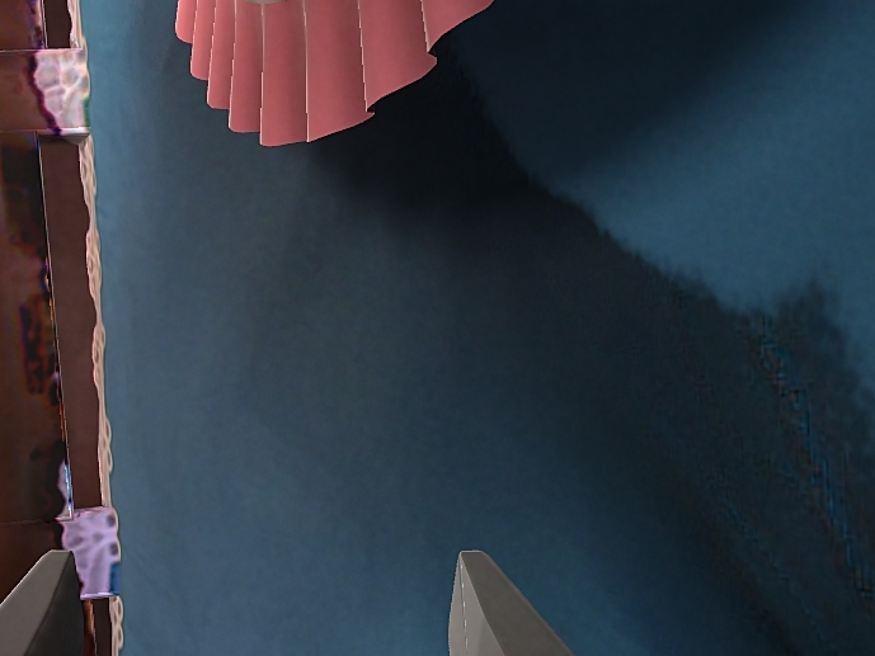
Q: how far is the point at (x=481, y=137) off the gripper centerline, left or right?
A) right by 6 centimeters B) left by 6 centimeters
A: A) right by 6 centimeters
Q: Along the approach vector, what's the offset from the TCP to the point at (x=390, y=4)?
A) 14 centimeters B) 8 centimeters
A: A) 14 centimeters
Q: Determine if the end effector, advanced 10 centimeters along its pointing direction, would still be short of the point at (x=481, y=137).
A) No B) Yes
A: B) Yes
Q: distance from fingertips to the point at (x=343, y=622)?
A) 97 centimeters B) 53 centimeters C) 28 centimeters D) 180 centimeters
A: C) 28 centimeters
Q: Is the robot's tool lined up with the point at (x=390, y=4), allowing 1 centimeter of error?
A) No B) Yes
A: A) No
